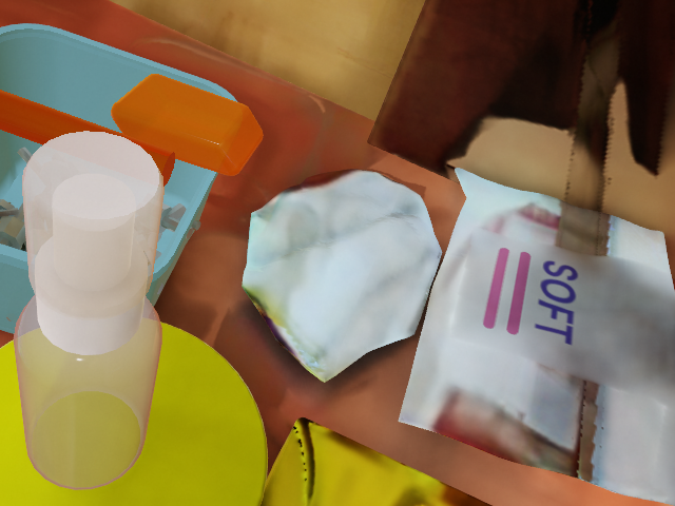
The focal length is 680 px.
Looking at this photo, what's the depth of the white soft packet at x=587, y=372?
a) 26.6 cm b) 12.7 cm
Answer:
a
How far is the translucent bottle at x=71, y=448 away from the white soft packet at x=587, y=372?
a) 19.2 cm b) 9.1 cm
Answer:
a
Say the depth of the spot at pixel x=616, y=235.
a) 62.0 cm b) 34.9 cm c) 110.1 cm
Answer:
b
